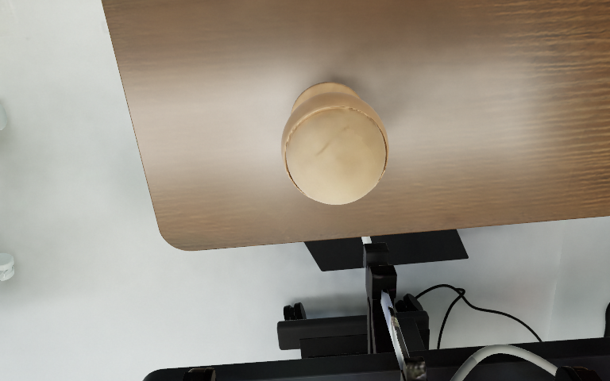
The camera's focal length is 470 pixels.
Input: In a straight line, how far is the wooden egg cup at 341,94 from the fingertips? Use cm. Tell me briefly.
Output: Close to 11.5 centimeters.
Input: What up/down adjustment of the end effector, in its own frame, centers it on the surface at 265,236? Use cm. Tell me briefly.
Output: Shift 4.4 centimeters down.
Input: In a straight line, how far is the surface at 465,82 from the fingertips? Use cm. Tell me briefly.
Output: Close to 16.8 centimeters.
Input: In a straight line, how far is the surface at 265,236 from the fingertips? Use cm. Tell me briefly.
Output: Close to 16.0 centimeters.
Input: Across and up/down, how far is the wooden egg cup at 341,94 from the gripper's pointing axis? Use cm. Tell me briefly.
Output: You'd move 0.5 centimeters to the left and 5.3 centimeters up.
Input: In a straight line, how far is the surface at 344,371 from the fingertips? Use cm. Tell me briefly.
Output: Close to 18.3 centimeters.
